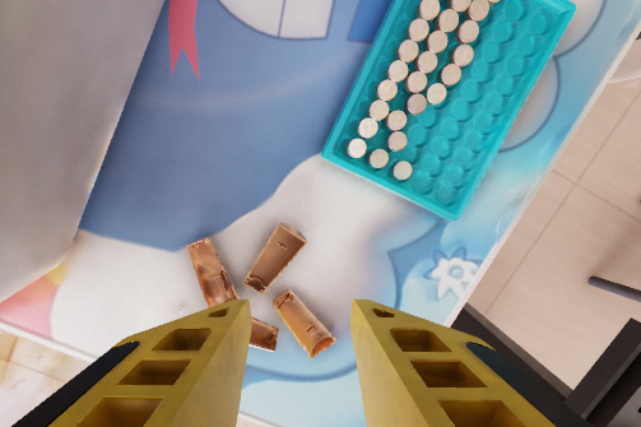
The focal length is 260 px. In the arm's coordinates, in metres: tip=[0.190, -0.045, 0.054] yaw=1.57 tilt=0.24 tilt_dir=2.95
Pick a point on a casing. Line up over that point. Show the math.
Casing: at (286, 241)
Spot straight below the gripper: (295, 240)
Gap right in the picture ≈ -0.006 m
Gap up in the picture ≈ -0.001 m
Picture right, in the arm's axes = (cos(yaw), sin(yaw)) = (cos(1.57), sin(1.57)) = (0.001, 1.000)
Picture up, in the arm's axes = (-sin(yaw), cos(yaw)) = (-1.000, 0.001)
Move = gap right × picture right + gap up × picture up = -0.006 × (0.001, 1.000) + (-0.001) × (-1.000, 0.001) = (0.001, -0.006) m
Goal = tip + move = (0.190, -0.045) + (0.001, -0.006) = (0.191, -0.051) m
Length of the move = √(0.001² + (-0.006)²) = 0.006 m
Lined up before moving (within 0.02 m)? 0.006 < 0.02, so yes
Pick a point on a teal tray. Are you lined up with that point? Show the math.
Teal tray: at (533, 23)
Spot straight below the gripper: (295, 240)
Gap right in the picture ≈ 0.137 m
Gap up in the picture ≈ 0.126 m
Picture right, in the arm's axes = (cos(yaw), sin(yaw)) = (cos(1.57), sin(1.57)) = (0.001, 1.000)
Picture up, in the arm's axes = (-sin(yaw), cos(yaw)) = (-1.000, 0.001)
Move = gap right × picture right + gap up × picture up = 0.137 × (0.001, 1.000) + 0.126 × (-1.000, 0.001) = (-0.126, 0.137) m
Goal = tip + move = (0.190, -0.045) + (-0.126, 0.137) = (0.064, 0.092) m
Length of the move = √((-0.126)² + 0.137²) = 0.186 m
Lined up (within 0.02 m)? 0.186 ≥ 0.02, so no
